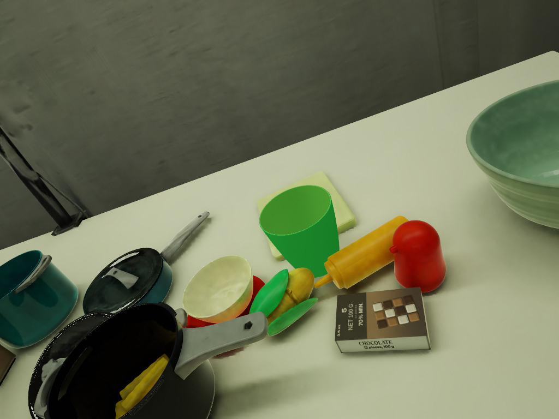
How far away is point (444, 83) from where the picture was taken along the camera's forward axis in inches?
33.40

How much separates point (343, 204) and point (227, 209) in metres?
0.200

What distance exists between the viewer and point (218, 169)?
972mm

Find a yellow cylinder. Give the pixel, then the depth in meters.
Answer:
(356, 259), 0.349 meters

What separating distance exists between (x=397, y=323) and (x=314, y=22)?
67.5 centimetres

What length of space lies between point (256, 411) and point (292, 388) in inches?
1.39

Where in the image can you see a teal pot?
(28, 316)

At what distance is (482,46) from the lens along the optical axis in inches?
31.40

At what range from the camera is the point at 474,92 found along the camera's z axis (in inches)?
22.08

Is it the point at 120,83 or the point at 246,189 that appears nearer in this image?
the point at 246,189

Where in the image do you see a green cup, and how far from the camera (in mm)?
(311, 237), 343 mm

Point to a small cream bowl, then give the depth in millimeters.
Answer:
(219, 293), 419 millimeters

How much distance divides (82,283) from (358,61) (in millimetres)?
700

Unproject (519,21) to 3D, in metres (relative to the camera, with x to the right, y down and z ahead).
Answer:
(0.505, -0.396, 0.765)

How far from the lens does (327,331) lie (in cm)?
33.8

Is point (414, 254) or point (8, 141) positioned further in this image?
point (8, 141)

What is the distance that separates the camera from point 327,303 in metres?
0.363

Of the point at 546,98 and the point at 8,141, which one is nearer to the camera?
the point at 546,98

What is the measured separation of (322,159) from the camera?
0.578 meters

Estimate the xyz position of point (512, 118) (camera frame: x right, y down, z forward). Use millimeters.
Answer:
(234, -92, 366)

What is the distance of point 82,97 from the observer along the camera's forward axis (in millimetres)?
848
